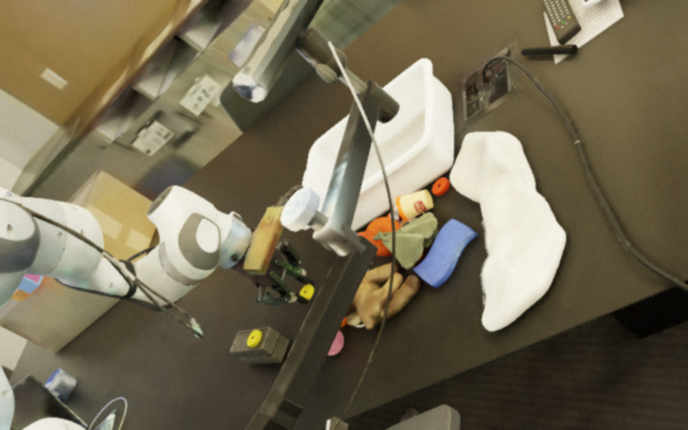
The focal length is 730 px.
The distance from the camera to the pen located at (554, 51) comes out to 1.29 m.
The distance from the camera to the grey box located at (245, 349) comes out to 1.46 m.
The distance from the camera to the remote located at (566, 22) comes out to 1.30 m.
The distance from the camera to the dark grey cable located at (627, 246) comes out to 0.92 m.
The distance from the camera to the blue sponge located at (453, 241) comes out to 1.20 m.
